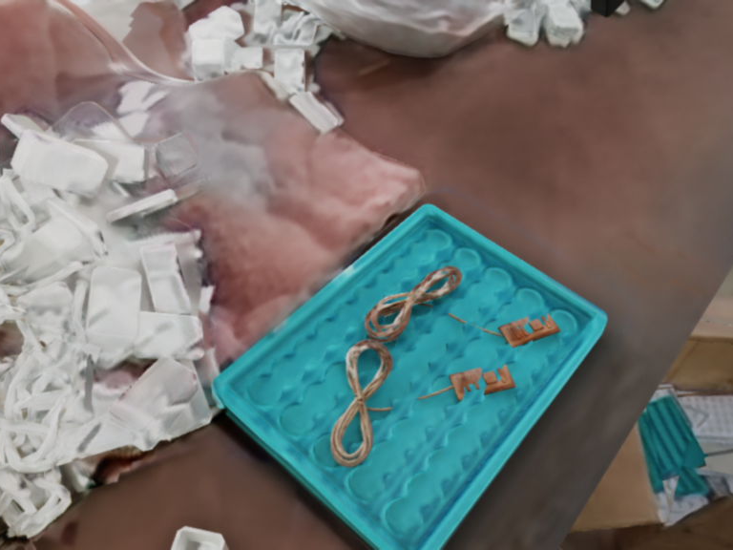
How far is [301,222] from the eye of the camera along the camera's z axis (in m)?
0.270

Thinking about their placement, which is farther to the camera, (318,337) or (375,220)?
(375,220)

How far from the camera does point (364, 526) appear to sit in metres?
0.196

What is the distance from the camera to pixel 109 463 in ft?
0.673

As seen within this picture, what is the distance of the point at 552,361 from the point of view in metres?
0.242

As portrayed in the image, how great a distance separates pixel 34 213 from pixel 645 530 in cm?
84.3

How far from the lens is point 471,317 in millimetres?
255

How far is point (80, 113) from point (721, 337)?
3.053ft

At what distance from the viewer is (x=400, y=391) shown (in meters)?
0.232

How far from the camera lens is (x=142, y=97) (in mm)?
279

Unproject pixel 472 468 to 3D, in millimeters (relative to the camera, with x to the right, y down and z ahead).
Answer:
(36, 65, 215)

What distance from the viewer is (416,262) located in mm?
270

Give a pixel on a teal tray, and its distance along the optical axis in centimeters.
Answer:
[470, 441], 22.3 centimeters

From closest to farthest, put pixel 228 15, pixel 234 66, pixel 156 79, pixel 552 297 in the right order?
1. pixel 552 297
2. pixel 156 79
3. pixel 234 66
4. pixel 228 15

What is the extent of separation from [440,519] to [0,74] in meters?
0.227

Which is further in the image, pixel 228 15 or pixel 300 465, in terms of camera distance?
pixel 228 15

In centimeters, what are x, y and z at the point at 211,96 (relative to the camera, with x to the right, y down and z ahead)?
(-7.6, -8.7, 30.9)

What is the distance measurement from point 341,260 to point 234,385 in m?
0.069
